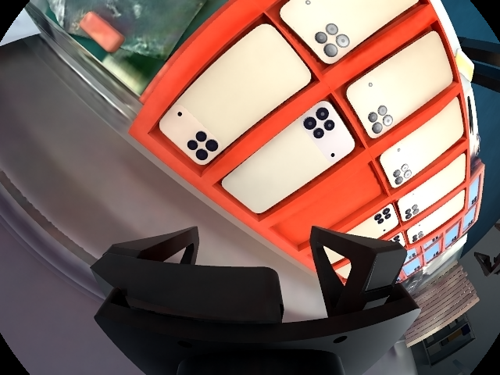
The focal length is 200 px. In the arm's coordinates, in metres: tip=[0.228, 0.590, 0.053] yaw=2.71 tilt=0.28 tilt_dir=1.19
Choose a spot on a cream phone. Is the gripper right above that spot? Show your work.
Cream phone: pixel (244, 86)
Where the gripper would land: (251, 163)
Gap right in the picture ≈ -0.008 m
Gap up in the picture ≈ 0.091 m
Picture right, in the arm's axes = (cos(yaw), sin(yaw)) = (cos(2.71), sin(2.71)) = (-0.908, 0.418)
Picture up, in the arm's axes = (-sin(yaw), cos(yaw)) = (-0.418, -0.908)
Move = gap right × picture right + gap up × picture up = -0.008 × (-0.908, 0.418) + 0.091 × (-0.418, -0.908) = (-0.031, -0.086) m
Goal = tip + move = (0.228, 0.590) + (-0.031, -0.086) = (0.197, 0.504) m
Distance to move = √((-0.031)² + (-0.086)²) = 0.091 m
Lined up (within 0.02 m)? 0.091 ≥ 0.02, so no
